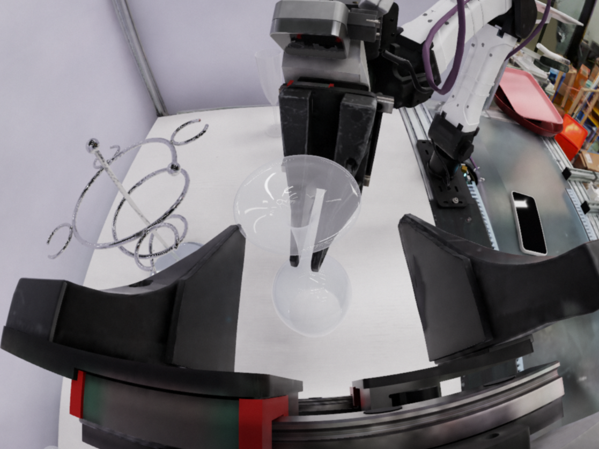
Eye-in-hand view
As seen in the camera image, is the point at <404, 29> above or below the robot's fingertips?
In the camera image, the point at <404, 29> is above the robot's fingertips.
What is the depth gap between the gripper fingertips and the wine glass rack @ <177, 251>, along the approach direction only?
In the pointing direction, the distance still to close between the jaws and the wine glass rack @ <177, 251> is 140 millimetres.
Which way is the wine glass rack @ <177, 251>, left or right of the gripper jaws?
To center on the wine glass rack @ <177, 251>, the arm must translate left.
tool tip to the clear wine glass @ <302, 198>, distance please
The clear wine glass @ <302, 198> is located 18 millimetres from the end effector's fingertips.
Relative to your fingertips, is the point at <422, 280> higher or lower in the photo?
The point at <422, 280> is lower in the photo.
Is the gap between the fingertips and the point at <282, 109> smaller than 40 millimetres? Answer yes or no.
no
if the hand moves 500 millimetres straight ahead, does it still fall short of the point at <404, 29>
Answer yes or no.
no
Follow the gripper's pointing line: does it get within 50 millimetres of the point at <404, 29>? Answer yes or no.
no
